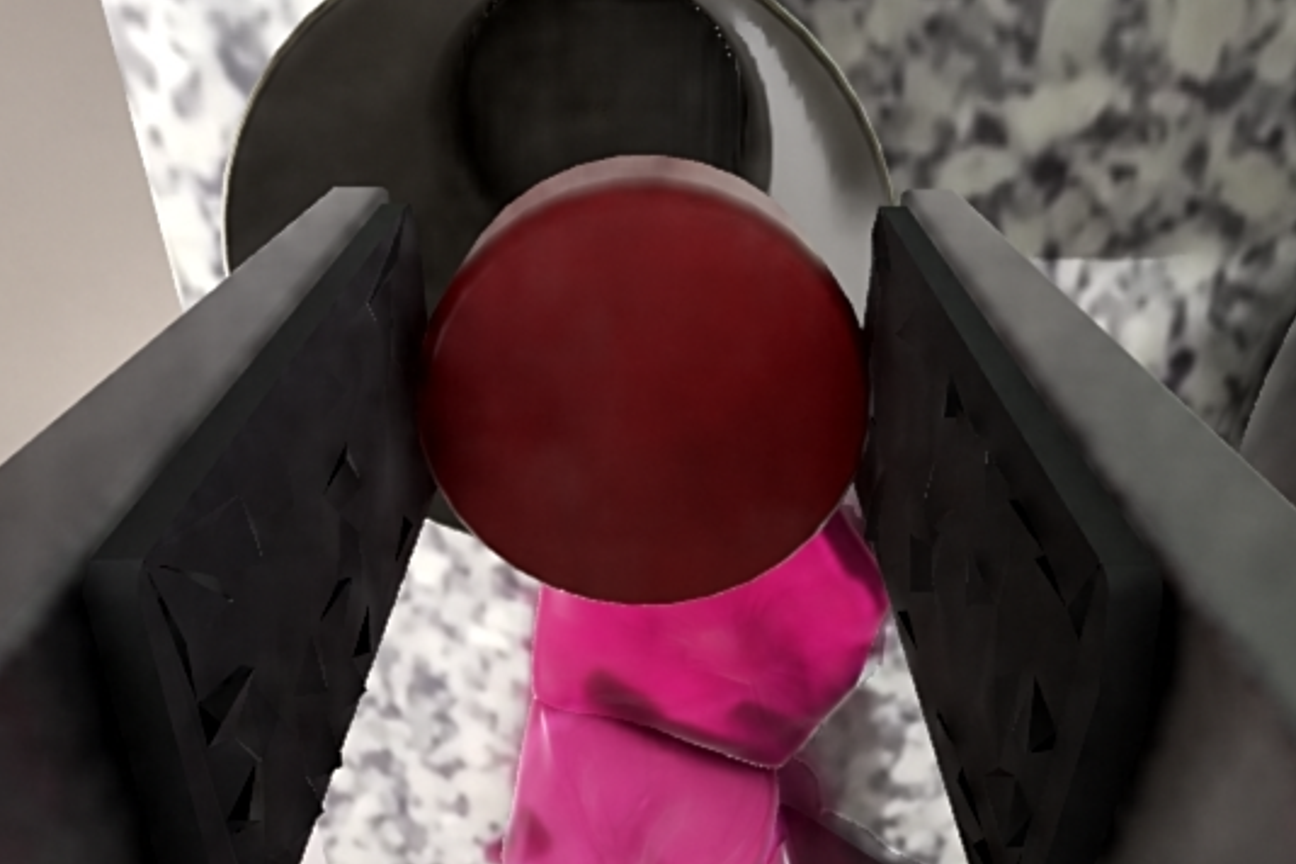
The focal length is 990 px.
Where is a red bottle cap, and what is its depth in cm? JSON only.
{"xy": [607, 445], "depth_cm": 7.2}
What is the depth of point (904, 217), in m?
0.070
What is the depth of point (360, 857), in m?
0.314
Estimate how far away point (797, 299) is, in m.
0.068
